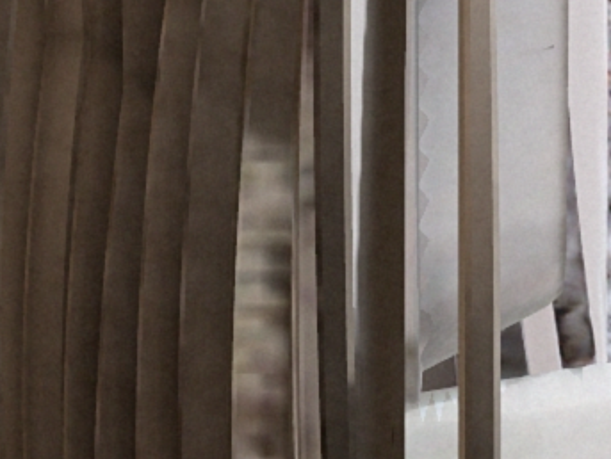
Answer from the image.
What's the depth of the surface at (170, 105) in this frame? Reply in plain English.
Roughly 15.9 centimetres from the viewpoint.
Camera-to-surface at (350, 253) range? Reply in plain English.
The surface at (350, 253) sits about 10.7 centimetres away.
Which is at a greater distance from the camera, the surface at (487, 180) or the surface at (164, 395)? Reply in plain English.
The surface at (164, 395) is deeper.
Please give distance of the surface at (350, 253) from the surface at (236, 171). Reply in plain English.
About 3.8 centimetres, straight-line.
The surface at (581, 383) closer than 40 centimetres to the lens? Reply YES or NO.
NO
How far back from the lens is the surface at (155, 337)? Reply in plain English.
It's 15.0 centimetres away.
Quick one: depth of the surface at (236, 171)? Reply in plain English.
About 14.4 centimetres from the camera.
